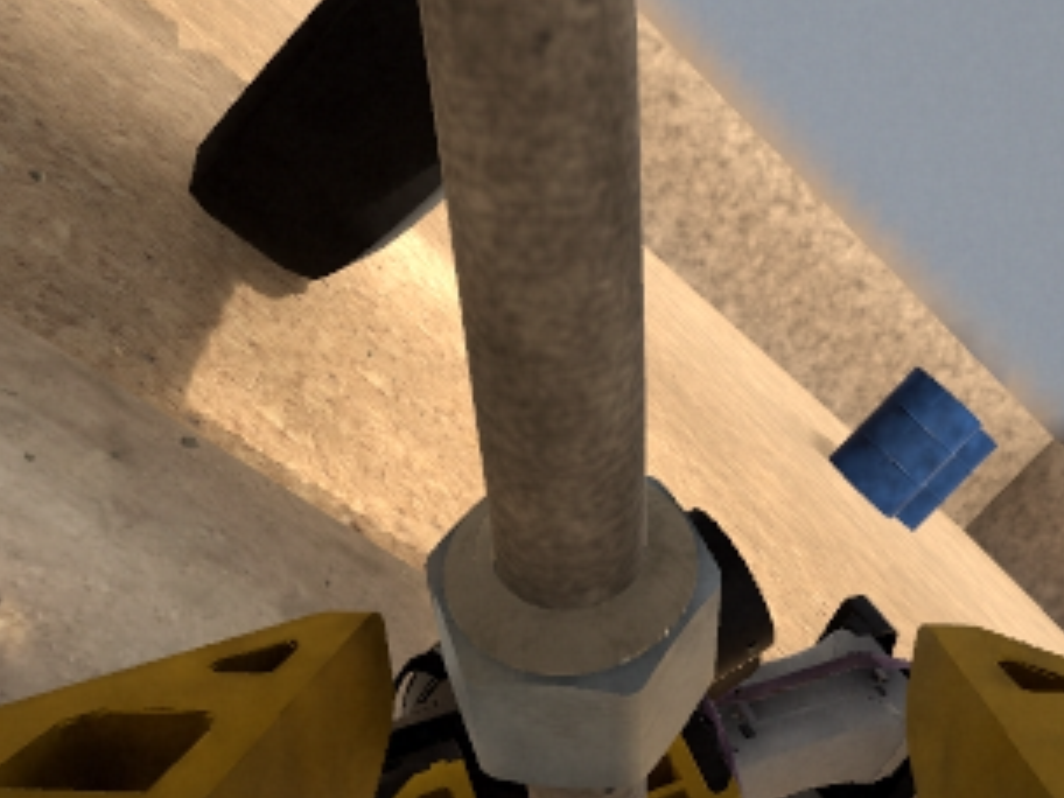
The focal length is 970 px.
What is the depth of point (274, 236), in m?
1.378
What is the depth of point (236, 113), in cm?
126.5
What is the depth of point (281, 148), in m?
1.227
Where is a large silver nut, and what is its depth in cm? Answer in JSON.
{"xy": [551, 712], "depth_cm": 9.0}
